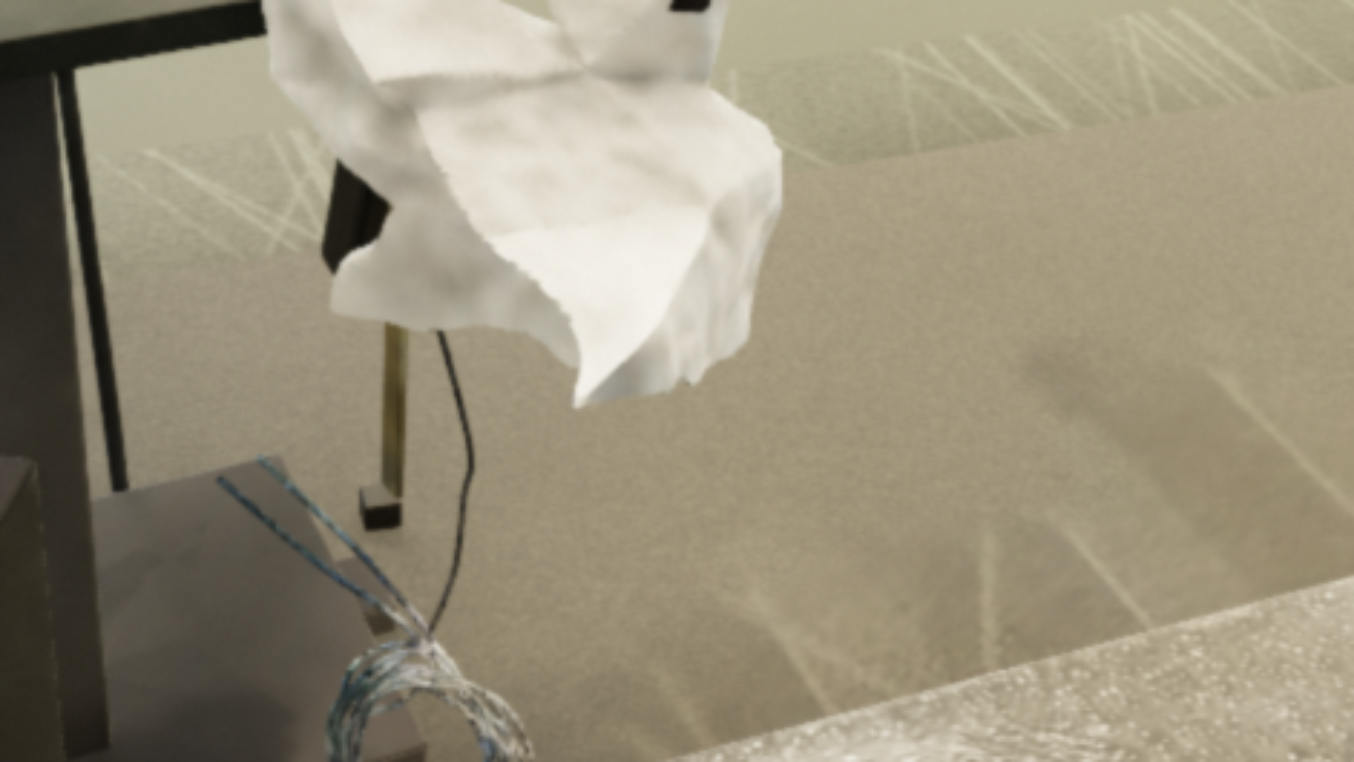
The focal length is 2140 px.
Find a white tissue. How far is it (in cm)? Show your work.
Position in the image: (406, 76)
Endpoints: (299, 107), (715, 59)
Apparent size = √((715 − 299)² + (107 − 59)²) = 419 px
Physical size ≈ 9.9 cm
Distance = focal length × physical size ÷ apparent size = 2140 × 9.9 ÷ 419 = 50.6 cm
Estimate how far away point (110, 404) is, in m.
1.672
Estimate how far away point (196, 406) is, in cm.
195.7
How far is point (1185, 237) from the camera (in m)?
2.346
